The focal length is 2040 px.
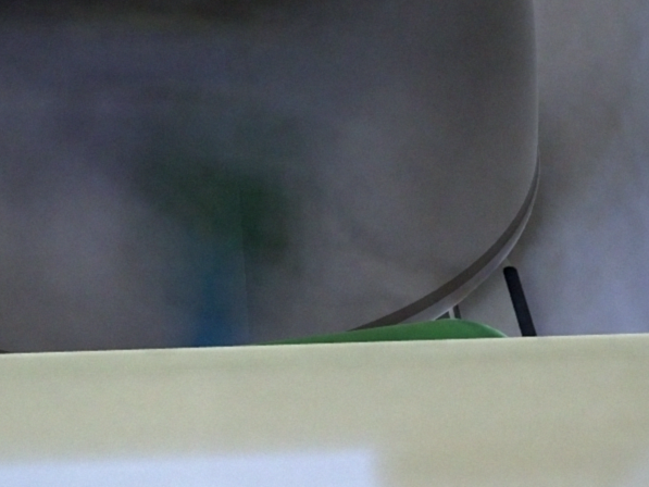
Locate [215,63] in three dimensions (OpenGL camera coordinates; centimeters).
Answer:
(-2.3, 3.8, -43.2)

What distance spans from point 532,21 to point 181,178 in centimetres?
11.3

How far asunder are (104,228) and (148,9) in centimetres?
5.0

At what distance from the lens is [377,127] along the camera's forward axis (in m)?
0.452

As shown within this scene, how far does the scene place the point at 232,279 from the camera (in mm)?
454

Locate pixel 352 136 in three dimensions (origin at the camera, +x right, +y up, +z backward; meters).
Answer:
(0.006, 0.024, -0.449)

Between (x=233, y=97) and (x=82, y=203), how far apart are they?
0.041 m

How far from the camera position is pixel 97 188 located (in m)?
0.441

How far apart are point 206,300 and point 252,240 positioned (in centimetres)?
1.8

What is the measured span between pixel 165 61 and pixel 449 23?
0.069m

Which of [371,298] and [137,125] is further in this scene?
[371,298]

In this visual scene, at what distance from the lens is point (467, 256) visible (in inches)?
19.31

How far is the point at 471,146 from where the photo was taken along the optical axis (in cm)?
47.6

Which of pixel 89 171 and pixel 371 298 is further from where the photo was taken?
pixel 371 298

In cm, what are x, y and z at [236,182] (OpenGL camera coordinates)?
(-1.9, 1.3, -44.2)

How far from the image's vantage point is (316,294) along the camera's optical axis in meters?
0.463

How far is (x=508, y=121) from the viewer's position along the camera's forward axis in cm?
49.0

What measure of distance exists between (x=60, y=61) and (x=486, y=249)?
0.123 meters

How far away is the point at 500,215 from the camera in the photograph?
0.499 metres

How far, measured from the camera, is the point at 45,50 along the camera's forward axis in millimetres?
432
